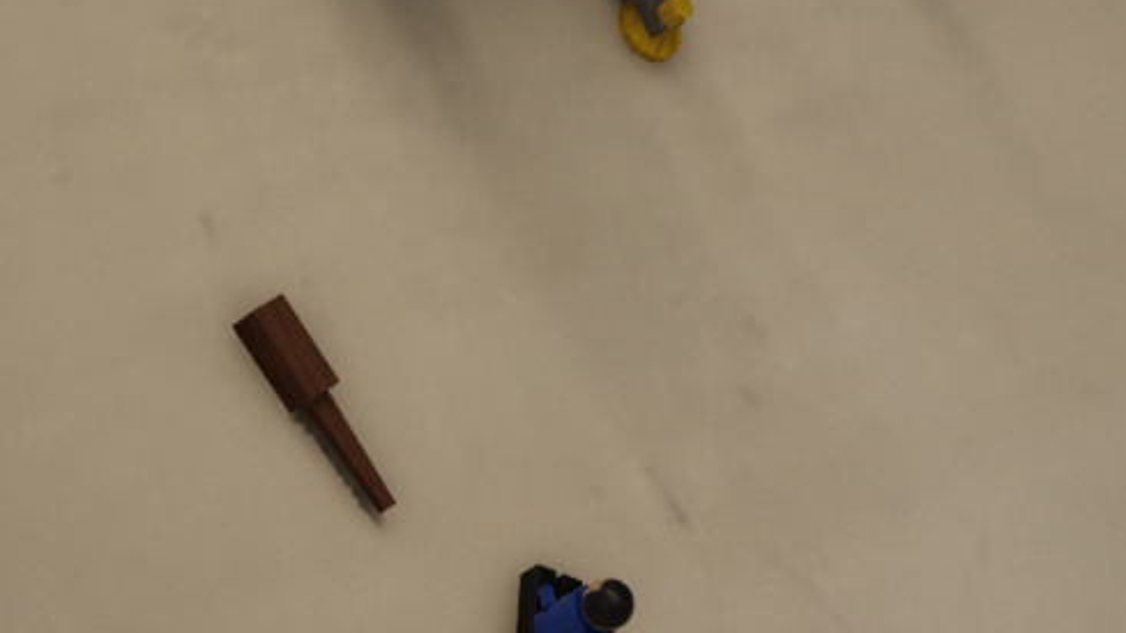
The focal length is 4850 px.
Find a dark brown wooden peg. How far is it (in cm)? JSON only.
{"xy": [272, 355], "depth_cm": 145.6}
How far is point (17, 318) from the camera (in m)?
1.411
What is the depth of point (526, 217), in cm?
156.1
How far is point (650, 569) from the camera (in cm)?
153.0
